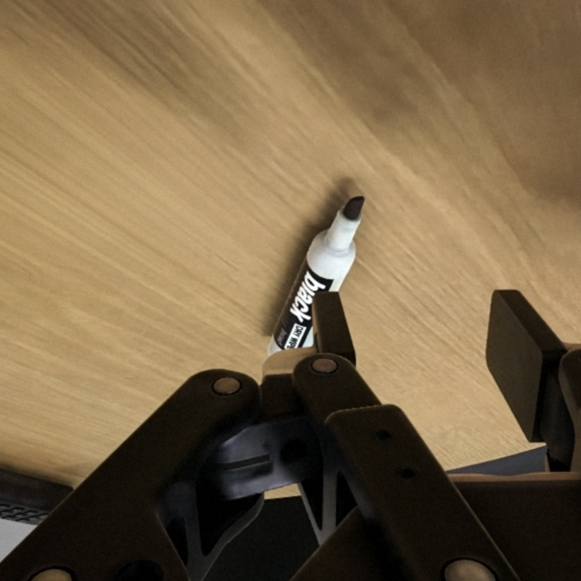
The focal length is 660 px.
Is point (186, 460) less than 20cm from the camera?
Yep.
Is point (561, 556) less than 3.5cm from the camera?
Nope.
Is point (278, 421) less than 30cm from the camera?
Yep.
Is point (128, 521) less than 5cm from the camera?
Nope.
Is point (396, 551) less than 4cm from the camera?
Nope.
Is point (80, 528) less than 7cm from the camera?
Nope.
